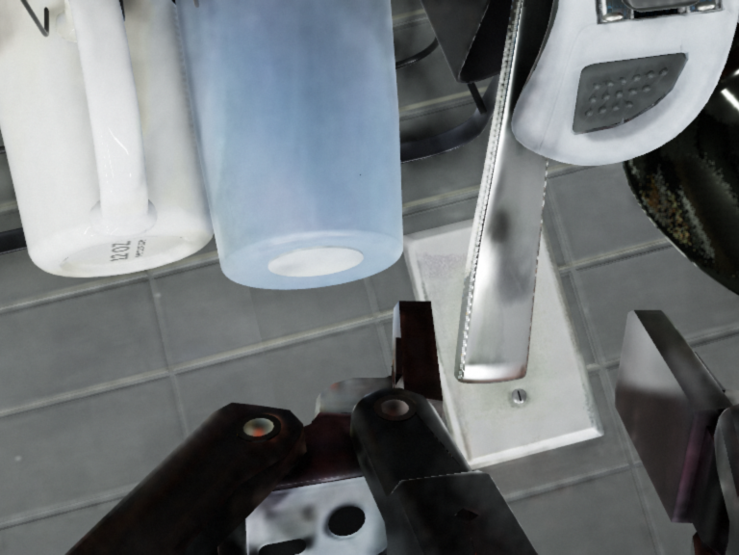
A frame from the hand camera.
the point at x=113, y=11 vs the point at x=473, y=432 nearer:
the point at x=113, y=11
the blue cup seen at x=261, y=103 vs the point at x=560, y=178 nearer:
the blue cup seen at x=261, y=103
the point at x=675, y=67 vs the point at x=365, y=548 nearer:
the point at x=365, y=548
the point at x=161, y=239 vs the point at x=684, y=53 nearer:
the point at x=684, y=53
